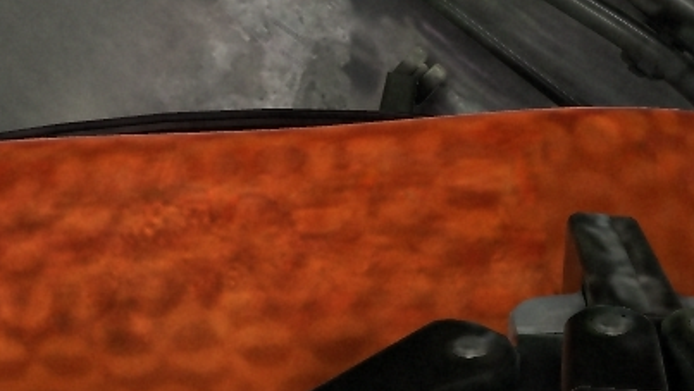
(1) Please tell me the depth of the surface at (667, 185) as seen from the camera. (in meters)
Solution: About 0.228 meters.
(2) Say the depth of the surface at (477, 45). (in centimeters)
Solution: About 115.8 centimeters.
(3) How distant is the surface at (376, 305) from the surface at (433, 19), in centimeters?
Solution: About 96.6 centimeters.
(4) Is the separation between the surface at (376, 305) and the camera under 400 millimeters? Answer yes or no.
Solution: Yes.
